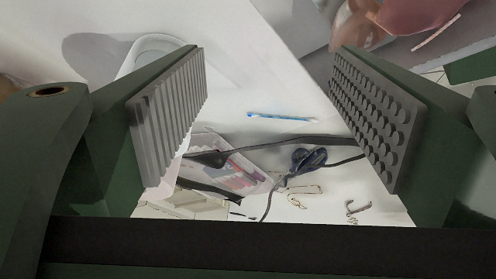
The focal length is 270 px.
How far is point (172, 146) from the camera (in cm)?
7.6
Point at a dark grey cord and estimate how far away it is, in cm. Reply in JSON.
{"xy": [270, 194], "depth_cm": 45.8}
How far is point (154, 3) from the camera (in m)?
0.21
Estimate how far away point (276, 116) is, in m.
0.31
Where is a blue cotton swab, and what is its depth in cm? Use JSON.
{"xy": [315, 119], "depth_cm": 30.9}
